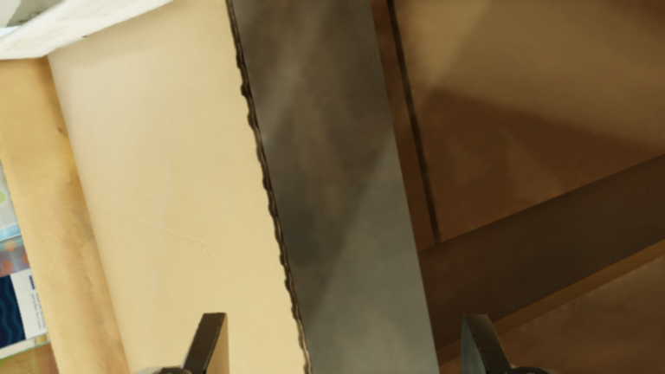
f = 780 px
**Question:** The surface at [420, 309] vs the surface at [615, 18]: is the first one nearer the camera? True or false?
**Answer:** true

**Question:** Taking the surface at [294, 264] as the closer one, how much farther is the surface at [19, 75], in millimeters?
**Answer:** 267

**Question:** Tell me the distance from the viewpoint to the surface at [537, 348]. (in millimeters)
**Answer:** 384

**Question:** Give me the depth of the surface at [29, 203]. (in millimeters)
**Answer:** 447

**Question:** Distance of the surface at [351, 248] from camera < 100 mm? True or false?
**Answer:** false

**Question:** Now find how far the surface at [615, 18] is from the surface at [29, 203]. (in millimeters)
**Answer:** 373

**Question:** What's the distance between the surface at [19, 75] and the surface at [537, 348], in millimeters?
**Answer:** 316

